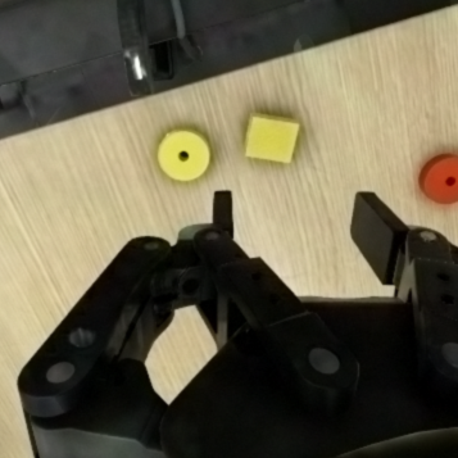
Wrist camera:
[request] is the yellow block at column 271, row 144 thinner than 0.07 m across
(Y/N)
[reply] Y
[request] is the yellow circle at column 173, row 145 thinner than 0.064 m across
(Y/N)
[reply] Y
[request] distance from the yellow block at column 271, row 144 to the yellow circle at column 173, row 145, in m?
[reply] roughly 0.067 m
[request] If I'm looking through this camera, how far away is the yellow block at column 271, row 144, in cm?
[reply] roughly 26.4 cm
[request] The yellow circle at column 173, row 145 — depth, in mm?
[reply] roughly 272 mm
